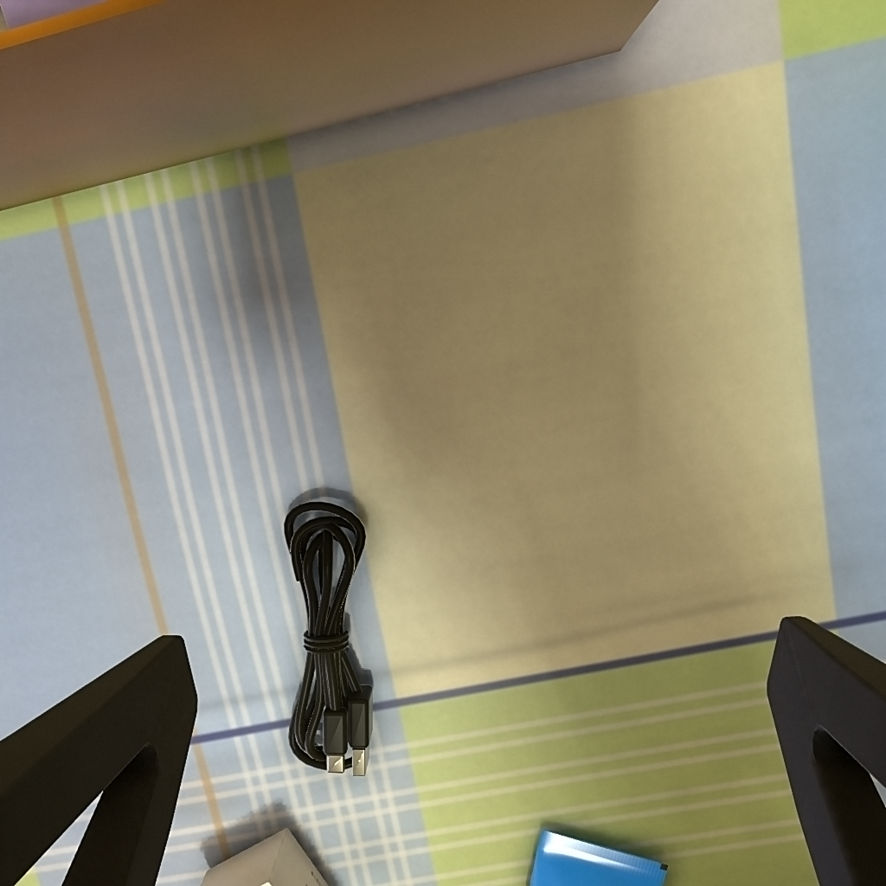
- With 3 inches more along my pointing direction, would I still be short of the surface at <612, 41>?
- yes
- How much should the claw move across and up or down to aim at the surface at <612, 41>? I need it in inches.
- right: 1.4 inches; up: 3.0 inches
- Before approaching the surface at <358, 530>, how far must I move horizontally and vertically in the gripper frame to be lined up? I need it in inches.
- left: 1.4 inches; down: 2.5 inches
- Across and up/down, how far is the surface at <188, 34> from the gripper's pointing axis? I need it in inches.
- left: 2.0 inches; up: 3.1 inches
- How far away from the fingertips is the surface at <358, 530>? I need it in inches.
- 5.6 inches
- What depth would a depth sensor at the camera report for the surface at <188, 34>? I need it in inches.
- 5.3 inches
